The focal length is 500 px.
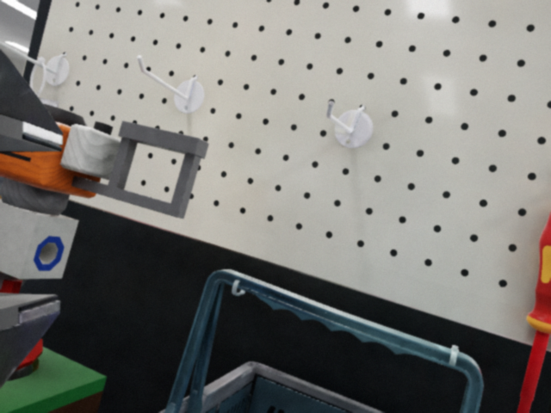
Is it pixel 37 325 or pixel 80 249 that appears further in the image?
pixel 80 249

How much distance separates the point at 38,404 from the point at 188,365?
103 mm

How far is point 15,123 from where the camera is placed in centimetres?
13.2

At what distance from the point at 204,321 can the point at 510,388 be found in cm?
29.1

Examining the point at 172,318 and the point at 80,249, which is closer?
the point at 172,318

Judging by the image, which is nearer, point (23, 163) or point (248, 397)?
point (23, 163)

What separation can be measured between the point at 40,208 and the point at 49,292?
388mm

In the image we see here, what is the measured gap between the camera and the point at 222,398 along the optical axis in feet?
1.445

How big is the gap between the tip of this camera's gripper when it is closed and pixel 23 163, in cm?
16.7

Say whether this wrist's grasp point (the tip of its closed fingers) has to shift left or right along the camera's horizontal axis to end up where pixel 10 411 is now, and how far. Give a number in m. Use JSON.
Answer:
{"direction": "left", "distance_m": 0.065}

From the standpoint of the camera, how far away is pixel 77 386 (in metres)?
0.321

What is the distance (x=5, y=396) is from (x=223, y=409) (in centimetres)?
20.7

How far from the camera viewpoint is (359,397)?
0.507m

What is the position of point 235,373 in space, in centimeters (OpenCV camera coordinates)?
(-3.8, 15.8, 46.7)

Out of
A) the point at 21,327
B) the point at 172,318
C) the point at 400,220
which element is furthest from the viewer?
the point at 172,318

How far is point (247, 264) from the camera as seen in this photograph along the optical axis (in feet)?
1.848

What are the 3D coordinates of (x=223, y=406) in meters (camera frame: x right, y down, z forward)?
(-0.047, 0.180, 0.445)

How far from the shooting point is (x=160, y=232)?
60.6cm

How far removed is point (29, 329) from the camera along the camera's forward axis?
138mm

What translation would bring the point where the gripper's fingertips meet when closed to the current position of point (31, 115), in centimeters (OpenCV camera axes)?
(1.3, -3.0, -1.8)

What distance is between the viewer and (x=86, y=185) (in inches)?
12.31

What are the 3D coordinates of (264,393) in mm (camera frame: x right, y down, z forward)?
(-11, 188, 496)

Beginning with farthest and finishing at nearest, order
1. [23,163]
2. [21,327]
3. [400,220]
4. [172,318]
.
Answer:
[172,318] → [400,220] → [23,163] → [21,327]

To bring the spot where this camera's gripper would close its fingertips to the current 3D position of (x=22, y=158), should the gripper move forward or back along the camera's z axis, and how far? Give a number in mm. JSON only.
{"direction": "forward", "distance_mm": 147}

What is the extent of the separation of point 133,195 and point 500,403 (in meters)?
0.381

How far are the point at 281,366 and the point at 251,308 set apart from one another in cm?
7.0

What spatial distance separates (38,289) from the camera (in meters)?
0.661
